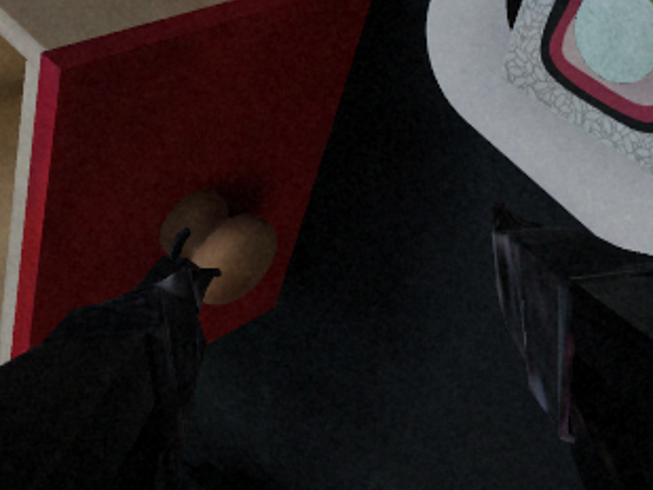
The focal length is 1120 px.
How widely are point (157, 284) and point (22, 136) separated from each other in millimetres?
95

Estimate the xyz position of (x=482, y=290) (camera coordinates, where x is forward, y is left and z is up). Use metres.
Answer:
(0.287, -0.040, -0.012)

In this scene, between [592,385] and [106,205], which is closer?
[592,385]

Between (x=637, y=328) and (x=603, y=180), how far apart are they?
110 mm

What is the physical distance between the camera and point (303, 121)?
0.277 m

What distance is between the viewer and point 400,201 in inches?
11.68

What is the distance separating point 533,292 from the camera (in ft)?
0.430

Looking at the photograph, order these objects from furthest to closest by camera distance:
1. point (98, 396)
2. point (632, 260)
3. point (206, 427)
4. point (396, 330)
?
1. point (206, 427)
2. point (396, 330)
3. point (632, 260)
4. point (98, 396)

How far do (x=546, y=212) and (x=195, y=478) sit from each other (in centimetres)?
17.9

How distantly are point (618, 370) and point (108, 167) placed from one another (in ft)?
0.481

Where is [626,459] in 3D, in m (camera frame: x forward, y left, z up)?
(0.120, -0.033, -0.023)

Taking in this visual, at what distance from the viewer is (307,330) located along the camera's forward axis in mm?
345

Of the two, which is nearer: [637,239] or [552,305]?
[552,305]

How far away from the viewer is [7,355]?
26.4 cm

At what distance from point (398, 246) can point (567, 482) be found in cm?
7.7

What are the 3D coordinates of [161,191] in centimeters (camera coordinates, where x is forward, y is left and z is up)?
(25.2, 3.7, 1.2)

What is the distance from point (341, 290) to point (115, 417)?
221mm

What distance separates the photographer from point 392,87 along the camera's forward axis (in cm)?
28.4

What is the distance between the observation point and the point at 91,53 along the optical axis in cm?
21.0

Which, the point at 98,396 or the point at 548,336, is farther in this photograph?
the point at 548,336

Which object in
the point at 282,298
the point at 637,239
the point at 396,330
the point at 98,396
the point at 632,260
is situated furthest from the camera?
the point at 282,298

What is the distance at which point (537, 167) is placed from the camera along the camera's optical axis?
0.217 m

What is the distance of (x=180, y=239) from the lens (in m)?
0.140
